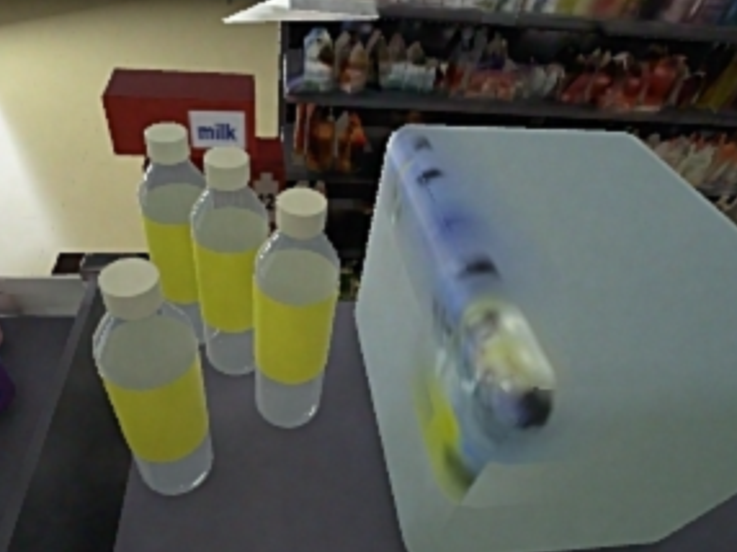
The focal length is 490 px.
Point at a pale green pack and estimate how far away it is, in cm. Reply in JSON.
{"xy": [532, 385], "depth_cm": 24.9}
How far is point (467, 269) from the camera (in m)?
0.308
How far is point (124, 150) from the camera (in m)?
1.416
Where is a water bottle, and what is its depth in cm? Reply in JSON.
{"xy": [166, 439], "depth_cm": 37.1}
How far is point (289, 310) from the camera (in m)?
0.374
